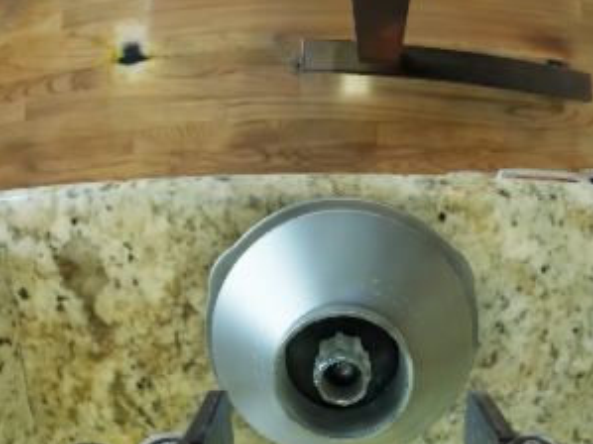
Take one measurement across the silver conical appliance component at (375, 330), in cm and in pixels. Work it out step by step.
True size: about 12.9 cm
Endpoints: (204, 330), (477, 330)
Apparent size = 477 - 204 = 273 px
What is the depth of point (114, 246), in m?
0.273
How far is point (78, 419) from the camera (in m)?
0.296
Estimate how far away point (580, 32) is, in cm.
107.4
